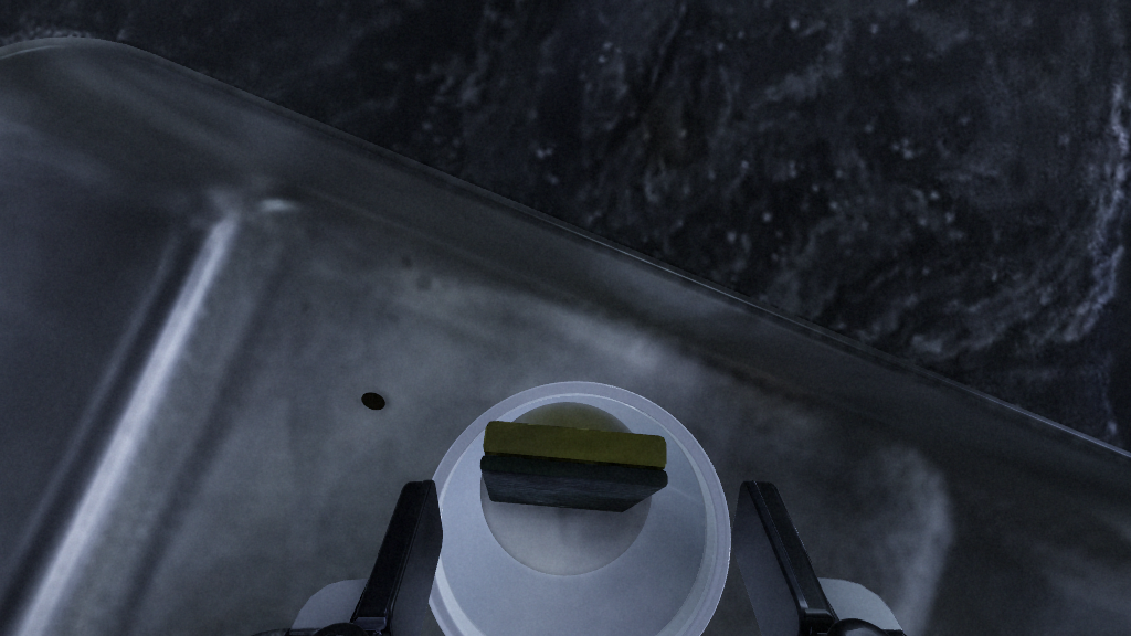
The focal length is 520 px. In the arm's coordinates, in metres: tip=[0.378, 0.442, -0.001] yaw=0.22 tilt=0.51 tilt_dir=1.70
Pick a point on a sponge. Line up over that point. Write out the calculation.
Sponge: pixel (525, 465)
Going straight down, the gripper lands at: (574, 447)
Gap right in the picture ≈ -0.018 m
Gap up in the picture ≈ -0.006 m
Picture right, in the arm's axes = (cos(yaw), sin(yaw)) = (cos(0.22), sin(0.22)) = (0.976, 0.218)
Picture up, in the arm's axes = (-sin(yaw), cos(yaw)) = (-0.218, 0.976)
Move = gap right × picture right + gap up × picture up = -0.018 × (0.976, 0.218) + (-0.006) × (-0.218, 0.976) = (-0.016, -0.010) m
Goal = tip + move = (0.378, 0.442) + (-0.016, -0.010) = (0.362, 0.432) m
Distance to move = √((-0.016)² + (-0.010)²) = 0.019 m
Lined up already (within 0.02 m)? 0.019 < 0.02, so yes
